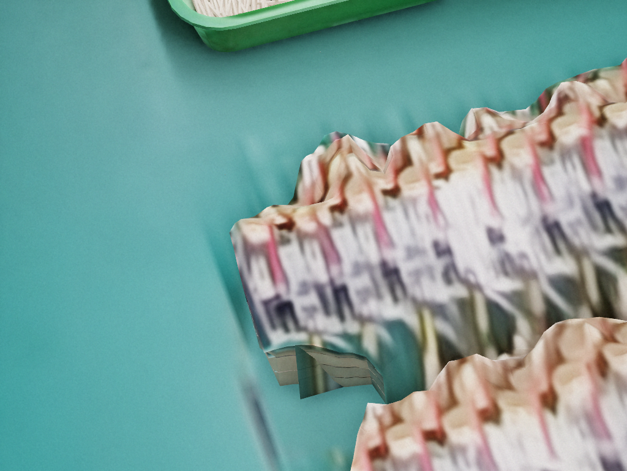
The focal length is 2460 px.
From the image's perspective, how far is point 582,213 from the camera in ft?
2.285

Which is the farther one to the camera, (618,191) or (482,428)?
(618,191)

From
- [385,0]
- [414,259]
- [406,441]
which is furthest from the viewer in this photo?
[385,0]

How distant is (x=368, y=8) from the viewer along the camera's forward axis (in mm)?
773

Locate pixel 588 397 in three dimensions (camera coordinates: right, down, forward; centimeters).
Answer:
(7.3, 4.3, 65.4)

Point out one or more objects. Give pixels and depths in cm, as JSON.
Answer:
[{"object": "stacked circuit board panels", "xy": [448, 199], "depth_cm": 70.0}]

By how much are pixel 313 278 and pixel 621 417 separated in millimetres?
99

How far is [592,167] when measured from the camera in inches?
27.63

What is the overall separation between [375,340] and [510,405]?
0.047 m

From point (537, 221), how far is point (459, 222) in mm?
22

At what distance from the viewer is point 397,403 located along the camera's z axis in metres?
0.663

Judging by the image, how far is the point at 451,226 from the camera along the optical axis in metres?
0.696

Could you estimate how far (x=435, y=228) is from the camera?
696 millimetres

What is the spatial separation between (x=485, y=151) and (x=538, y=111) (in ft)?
0.108

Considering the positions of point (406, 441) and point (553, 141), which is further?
point (553, 141)

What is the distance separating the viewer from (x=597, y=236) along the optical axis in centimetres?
69.3

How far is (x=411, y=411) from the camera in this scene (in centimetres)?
65.9

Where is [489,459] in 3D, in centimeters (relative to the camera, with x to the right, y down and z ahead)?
(4.6, 5.9, 64.6)
